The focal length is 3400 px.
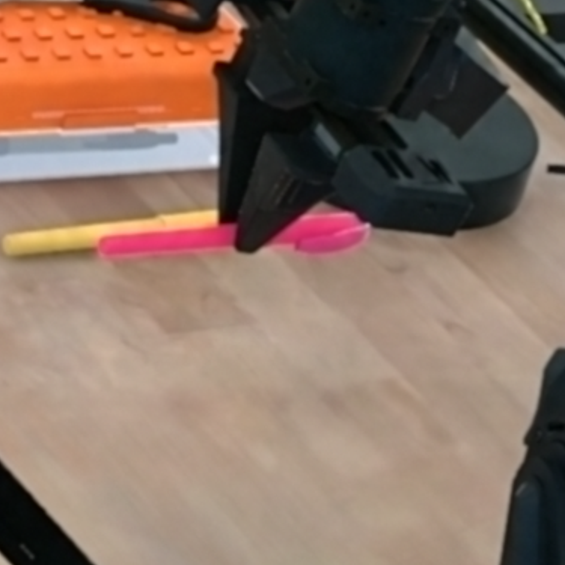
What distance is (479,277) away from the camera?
1.651 m

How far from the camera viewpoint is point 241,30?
4.877ft

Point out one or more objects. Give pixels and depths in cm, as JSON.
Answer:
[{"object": "pink highlighter", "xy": [192, 241], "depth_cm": 149.5}]

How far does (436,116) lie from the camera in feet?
4.893

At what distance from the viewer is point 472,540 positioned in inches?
57.07

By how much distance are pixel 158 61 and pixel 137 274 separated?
11.3 centimetres

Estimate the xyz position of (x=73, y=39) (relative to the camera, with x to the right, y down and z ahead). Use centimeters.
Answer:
(-9.9, -11.5, 161.0)

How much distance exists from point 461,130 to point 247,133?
9.6cm

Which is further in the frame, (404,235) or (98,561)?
(404,235)

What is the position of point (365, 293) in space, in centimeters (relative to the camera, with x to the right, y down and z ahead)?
(3.9, 0.5, 160.8)

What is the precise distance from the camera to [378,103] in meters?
1.460

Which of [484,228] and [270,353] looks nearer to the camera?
[270,353]

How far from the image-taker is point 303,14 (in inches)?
57.09

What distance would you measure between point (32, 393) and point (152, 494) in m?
0.079

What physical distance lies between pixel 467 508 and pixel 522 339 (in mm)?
160

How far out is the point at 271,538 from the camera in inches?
55.53

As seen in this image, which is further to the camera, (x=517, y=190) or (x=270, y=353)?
(x=517, y=190)

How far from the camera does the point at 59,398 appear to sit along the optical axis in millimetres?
1459
